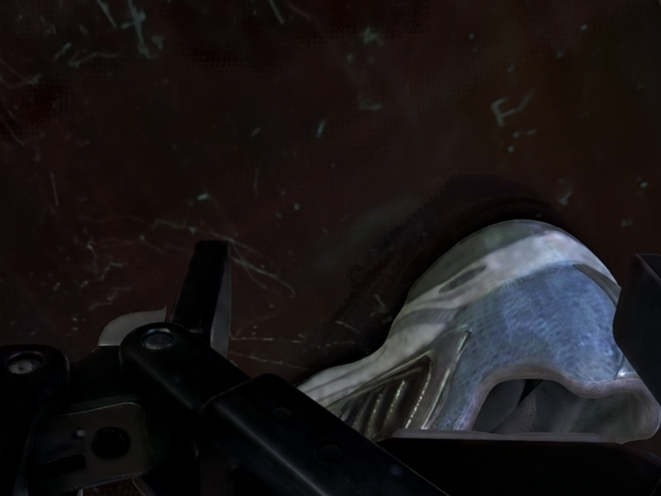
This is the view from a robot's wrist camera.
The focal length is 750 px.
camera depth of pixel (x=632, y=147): 345 millimetres
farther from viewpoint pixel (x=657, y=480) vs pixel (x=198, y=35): pixel (x=198, y=35)
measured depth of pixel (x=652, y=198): 357 millimetres
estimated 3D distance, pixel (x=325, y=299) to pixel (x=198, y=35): 139 millimetres
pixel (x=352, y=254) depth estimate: 360 millimetres
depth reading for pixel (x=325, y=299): 370 millimetres
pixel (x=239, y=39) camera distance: 312 millimetres
